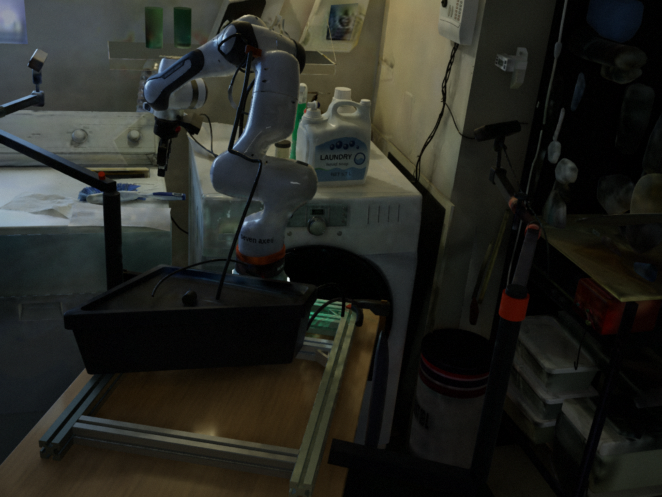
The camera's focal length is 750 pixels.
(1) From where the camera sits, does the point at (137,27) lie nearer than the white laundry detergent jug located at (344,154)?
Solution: no
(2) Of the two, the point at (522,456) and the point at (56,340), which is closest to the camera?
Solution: the point at (56,340)
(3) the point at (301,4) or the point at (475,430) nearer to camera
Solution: the point at (475,430)
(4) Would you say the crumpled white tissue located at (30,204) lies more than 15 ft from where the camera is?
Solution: no
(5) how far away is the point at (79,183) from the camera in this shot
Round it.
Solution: 8 ft
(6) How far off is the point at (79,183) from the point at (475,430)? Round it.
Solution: 5 ft
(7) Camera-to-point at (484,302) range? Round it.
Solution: 9 ft
